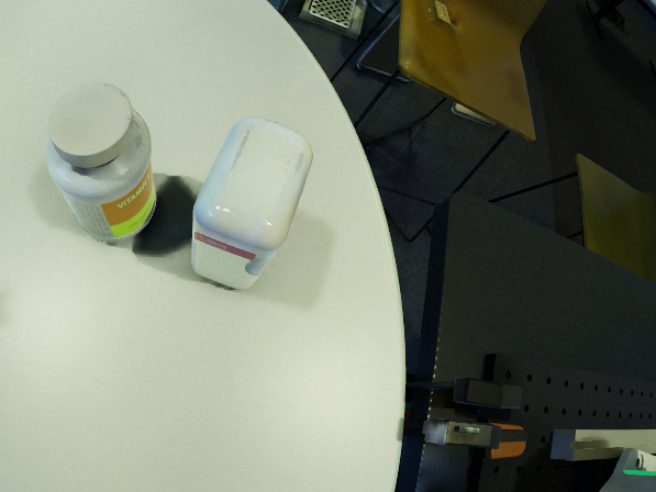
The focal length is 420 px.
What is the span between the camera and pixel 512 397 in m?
0.245

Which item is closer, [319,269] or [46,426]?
[46,426]

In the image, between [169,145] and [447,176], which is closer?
[169,145]

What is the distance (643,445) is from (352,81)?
1.734 metres

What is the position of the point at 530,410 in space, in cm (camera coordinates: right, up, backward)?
(16.3, -13.4, -29.2)

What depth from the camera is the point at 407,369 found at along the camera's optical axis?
1442mm

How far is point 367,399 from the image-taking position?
0.254 m

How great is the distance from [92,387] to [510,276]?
32.8 centimetres

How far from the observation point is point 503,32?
1.071 m

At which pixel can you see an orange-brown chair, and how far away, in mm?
(457, 31), 1007 mm

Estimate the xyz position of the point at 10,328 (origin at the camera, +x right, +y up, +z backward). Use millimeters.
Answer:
(-188, -48, -194)

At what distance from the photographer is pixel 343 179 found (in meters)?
0.299

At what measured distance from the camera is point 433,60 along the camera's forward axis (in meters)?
0.906

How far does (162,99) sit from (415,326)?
1.373 m

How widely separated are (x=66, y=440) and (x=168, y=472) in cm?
6.2

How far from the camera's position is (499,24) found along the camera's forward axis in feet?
3.483

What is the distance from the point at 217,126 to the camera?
0.279m

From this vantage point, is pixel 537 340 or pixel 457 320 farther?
pixel 537 340
